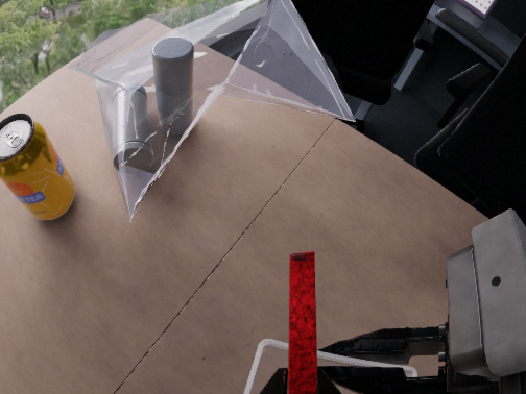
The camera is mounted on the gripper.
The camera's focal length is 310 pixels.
Input: Based on the hand-eye camera, up or down to aim at the grey cylinder seen at (166, 65)?
Output: Shift up, then it points at the grey cylinder seen at (166, 65).
Input: Is the clear plastic bag seen at (138, 123) within a radius of 71 cm around the gripper fingertips? Answer yes or no.
Output: Yes.
Input: lateral offset of the grey cylinder seen at (166, 65) from the gripper fingers?
Output: 13.1 cm to the left, approximately.
Input: I need to line up with the yellow drink can seen at (44, 183). How far sideways?
Output: Roughly 23.7 cm to the left.
Input: In the wrist camera, up or down from the end effector centerline, how far is the yellow drink can seen at (44, 183)?
Output: Should be 1.6 cm up.
